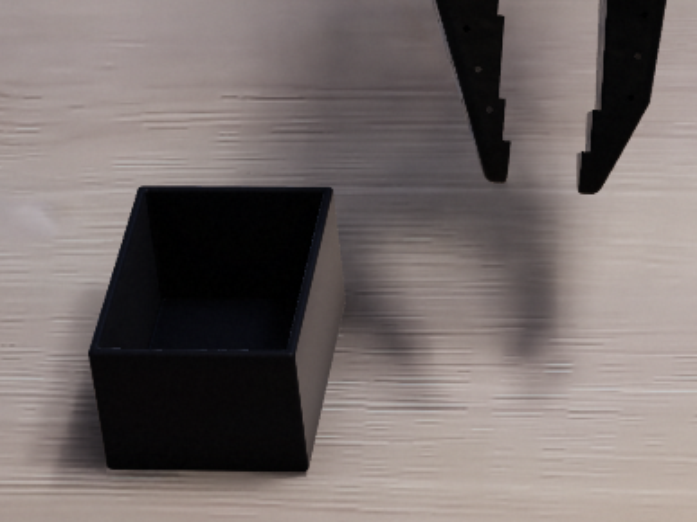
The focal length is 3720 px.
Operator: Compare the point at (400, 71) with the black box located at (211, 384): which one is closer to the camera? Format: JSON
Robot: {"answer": "black box located at (211, 384)"}
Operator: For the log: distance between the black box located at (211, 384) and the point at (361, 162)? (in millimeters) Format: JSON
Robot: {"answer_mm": 137}
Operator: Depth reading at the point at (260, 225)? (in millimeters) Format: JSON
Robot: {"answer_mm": 950}
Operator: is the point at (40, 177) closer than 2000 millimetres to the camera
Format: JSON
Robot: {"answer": true}
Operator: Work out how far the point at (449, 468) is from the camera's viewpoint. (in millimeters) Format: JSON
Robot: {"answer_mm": 906}
